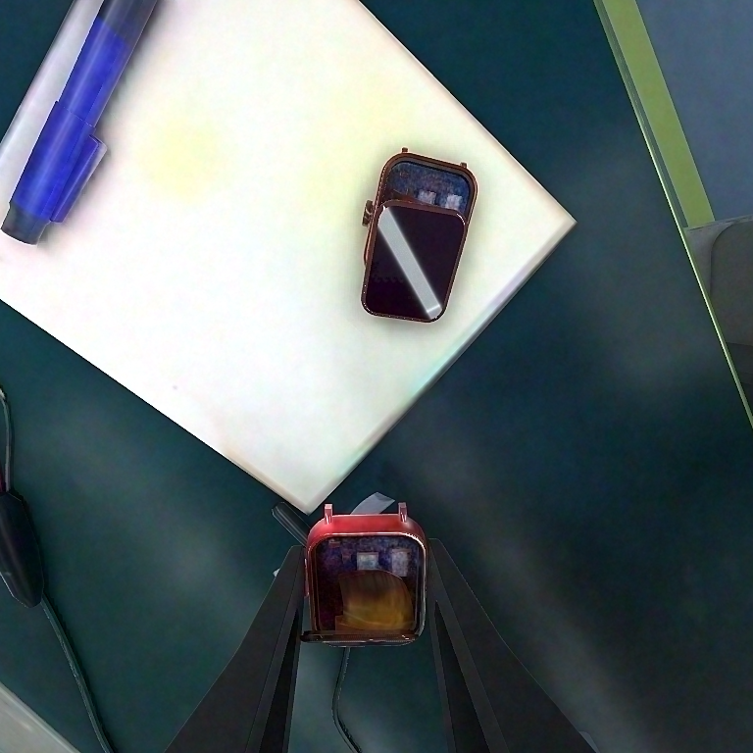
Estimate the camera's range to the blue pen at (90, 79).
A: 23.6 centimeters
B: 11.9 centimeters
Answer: B
